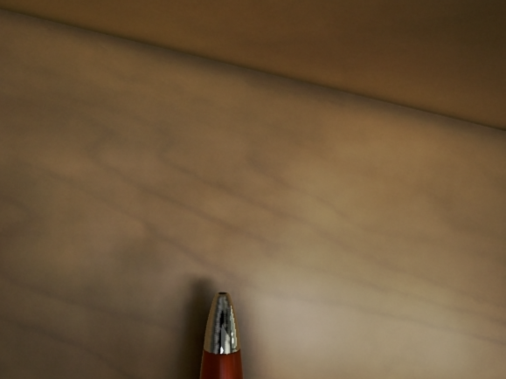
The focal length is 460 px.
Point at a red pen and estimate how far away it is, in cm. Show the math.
Pixel: (222, 376)
Edge pixels: (202, 355), (241, 355)
Span in pixels = 241 - 202 = 39 px
True span ≈ 1.0 cm
Depth = focal length × true span / span in pixels = 460 × 1.0 / 39 = 11.8 cm
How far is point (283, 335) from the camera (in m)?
0.14
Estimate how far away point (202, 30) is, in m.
0.11
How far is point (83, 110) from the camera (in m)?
0.13
